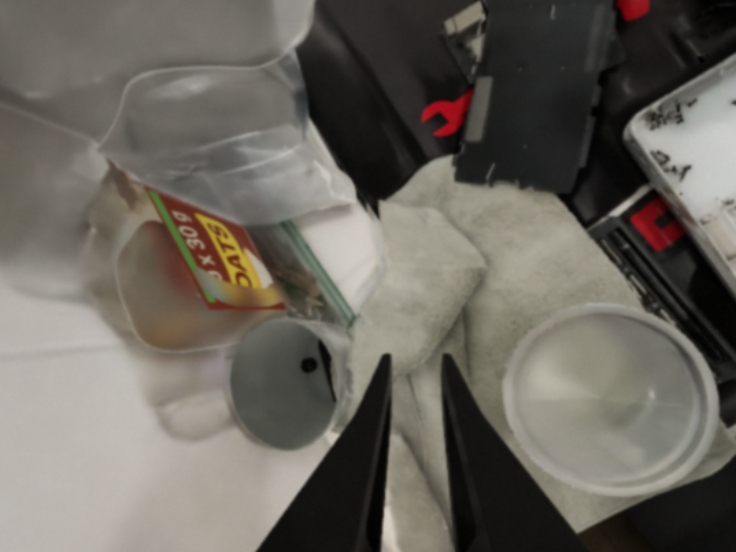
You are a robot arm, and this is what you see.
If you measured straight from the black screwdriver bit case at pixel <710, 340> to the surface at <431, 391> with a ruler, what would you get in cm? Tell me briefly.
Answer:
Best guess: 23.0 centimetres.
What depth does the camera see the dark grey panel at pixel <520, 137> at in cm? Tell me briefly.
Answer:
28.3 centimetres or so.
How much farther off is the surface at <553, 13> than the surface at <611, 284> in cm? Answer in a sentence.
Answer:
The gap is 4.5 centimetres.
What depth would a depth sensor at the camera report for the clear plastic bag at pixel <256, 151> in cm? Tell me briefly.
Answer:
Roughly 33.8 centimetres from the viewpoint.
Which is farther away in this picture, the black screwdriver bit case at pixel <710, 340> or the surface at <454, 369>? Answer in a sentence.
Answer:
I think the black screwdriver bit case at pixel <710, 340>.
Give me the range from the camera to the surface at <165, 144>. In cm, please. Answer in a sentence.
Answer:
The surface at <165, 144> sits about 33.0 centimetres away.
